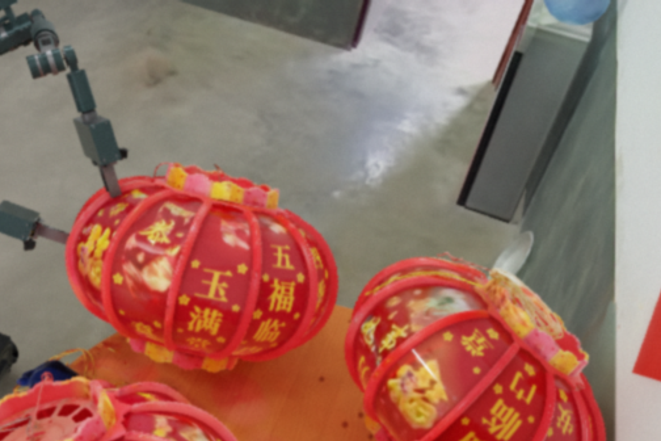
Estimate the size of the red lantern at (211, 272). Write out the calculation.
Actual span ≈ 59.6 cm
Edges: (76, 219), (327, 319)
Span in the image = √((327 − 76)² + (319 − 219)²) = 270 px
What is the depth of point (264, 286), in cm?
170.0
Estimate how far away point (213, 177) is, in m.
2.021
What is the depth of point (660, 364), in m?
1.620
